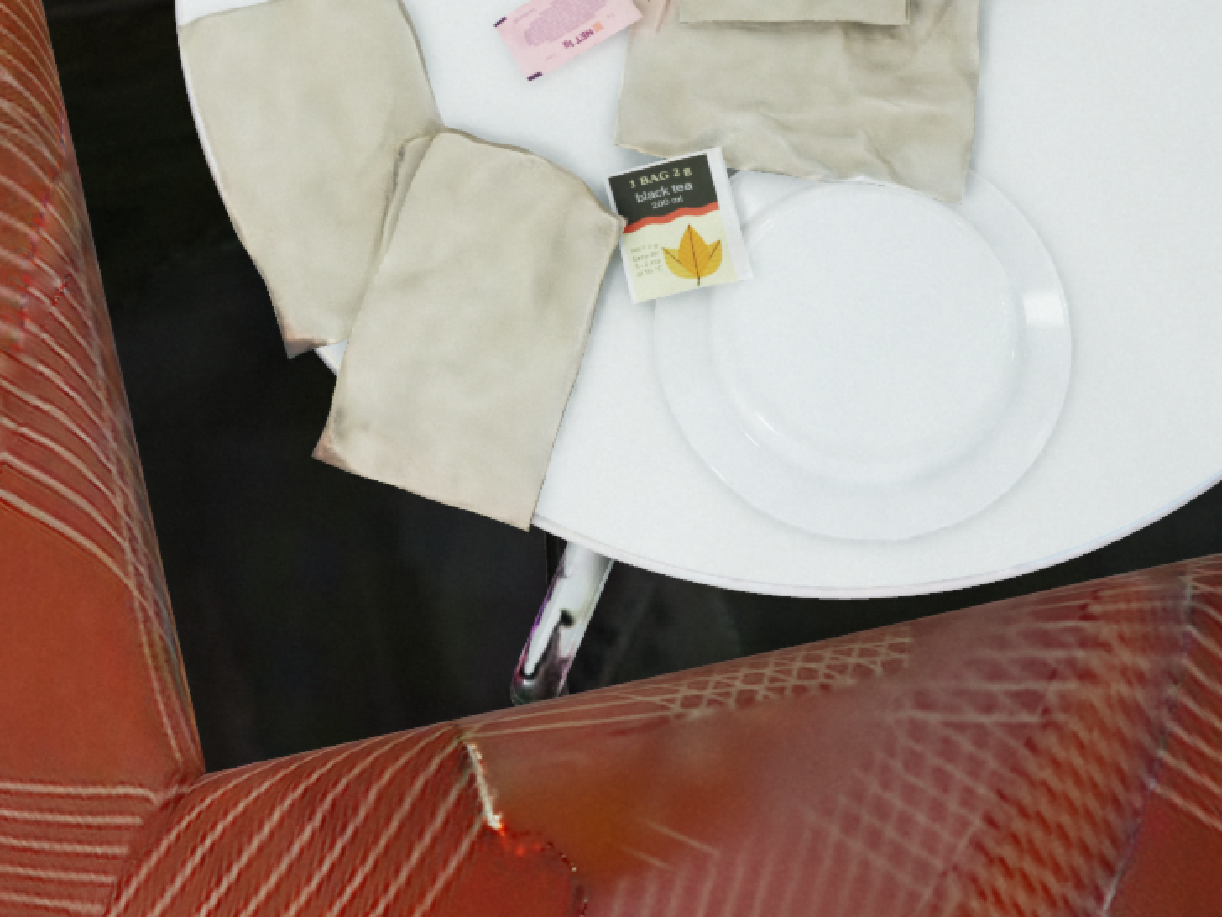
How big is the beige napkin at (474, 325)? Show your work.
Real size: about 16.6 cm
Edges: (418, 495), (532, 152)
Size in pixels = sqrt((532 - 418)^2 + (495 - 152)^2) = 361 px
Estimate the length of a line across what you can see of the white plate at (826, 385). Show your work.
Real size: about 18.9 cm
Edges: (656, 357), (1070, 354)
Size in pixels = sqrt((1070 - 656)^2 + (357 - 354)^2) = 414 px
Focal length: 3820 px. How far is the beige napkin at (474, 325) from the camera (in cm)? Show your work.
Distance = focal length * real size / size in pixels = 3820 * 16.6 / 361 = 175.7 cm
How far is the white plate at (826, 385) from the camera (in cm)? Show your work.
Distance = focal length * real size / size in pixels = 3820 * 18.9 / 414 = 174.4 cm
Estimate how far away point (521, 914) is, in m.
1.921
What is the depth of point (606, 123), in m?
1.771
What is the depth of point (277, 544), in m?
2.468
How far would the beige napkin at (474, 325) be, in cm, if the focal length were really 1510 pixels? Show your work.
Distance = focal length * real size / size in pixels = 1510 * 16.6 / 361 = 69.4 cm
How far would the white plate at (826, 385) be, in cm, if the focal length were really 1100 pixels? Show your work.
Distance = focal length * real size / size in pixels = 1100 * 18.9 / 414 = 50.2 cm
